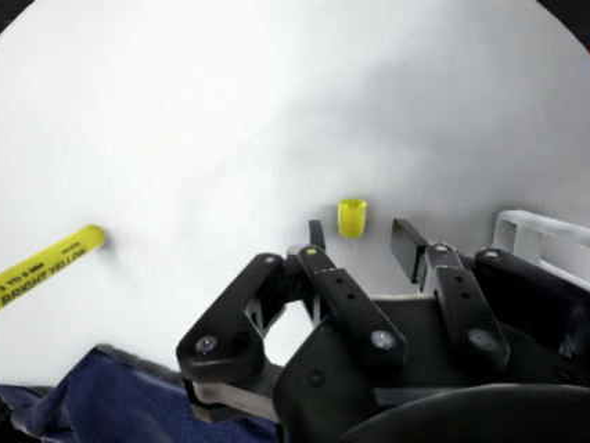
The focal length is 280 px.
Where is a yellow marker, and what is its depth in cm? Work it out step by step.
Location: (27, 272)
Edge pixels: (11, 267), (26, 293)
Apparent span = √((26 − 11)² + (293 − 267)²) = 30 px
Actual span ≈ 1.6 cm
Depth = focal length × actual span ÷ apparent span = 280 × 1.6 ÷ 30 = 14.9 cm
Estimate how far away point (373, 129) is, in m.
0.18
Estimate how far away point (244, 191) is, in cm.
20.2
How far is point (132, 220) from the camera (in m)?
0.21
